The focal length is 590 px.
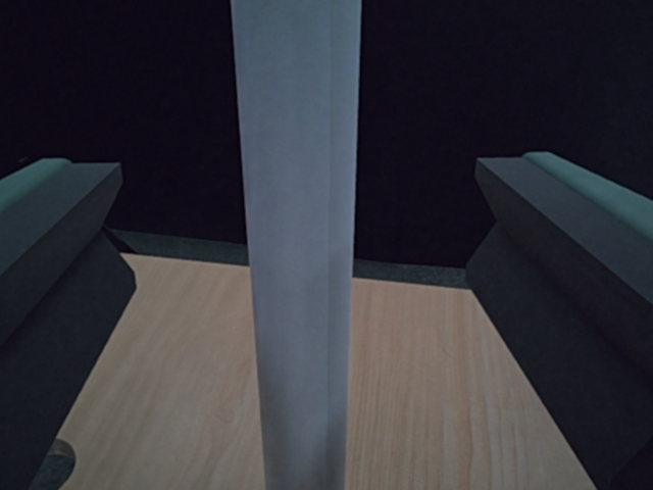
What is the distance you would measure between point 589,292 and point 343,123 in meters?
0.043

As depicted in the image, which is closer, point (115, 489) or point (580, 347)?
point (580, 347)

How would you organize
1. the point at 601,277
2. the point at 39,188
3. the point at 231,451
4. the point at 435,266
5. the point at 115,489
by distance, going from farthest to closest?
the point at 435,266 > the point at 231,451 > the point at 115,489 > the point at 39,188 > the point at 601,277

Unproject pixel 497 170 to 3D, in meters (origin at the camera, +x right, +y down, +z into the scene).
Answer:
(0.025, -0.011, 0.087)

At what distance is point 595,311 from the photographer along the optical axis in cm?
6.3

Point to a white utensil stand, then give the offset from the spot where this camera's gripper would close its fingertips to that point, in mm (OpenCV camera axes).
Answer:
(305,173), offset (1, -6, -12)

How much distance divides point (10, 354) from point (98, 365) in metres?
0.429

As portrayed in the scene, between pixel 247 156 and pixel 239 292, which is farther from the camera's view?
pixel 239 292

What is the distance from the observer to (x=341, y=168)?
0.092 m

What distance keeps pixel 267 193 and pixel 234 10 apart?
0.027m

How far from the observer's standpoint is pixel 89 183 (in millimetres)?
81

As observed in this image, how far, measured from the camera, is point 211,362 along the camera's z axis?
0.463 metres

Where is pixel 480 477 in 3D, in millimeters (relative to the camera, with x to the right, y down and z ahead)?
(97, 147, 377)

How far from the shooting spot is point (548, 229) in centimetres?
6.8

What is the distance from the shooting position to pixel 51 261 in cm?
6.6

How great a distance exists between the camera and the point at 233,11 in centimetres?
8.3

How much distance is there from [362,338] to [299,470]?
1.216 feet

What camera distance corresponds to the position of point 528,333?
77 millimetres
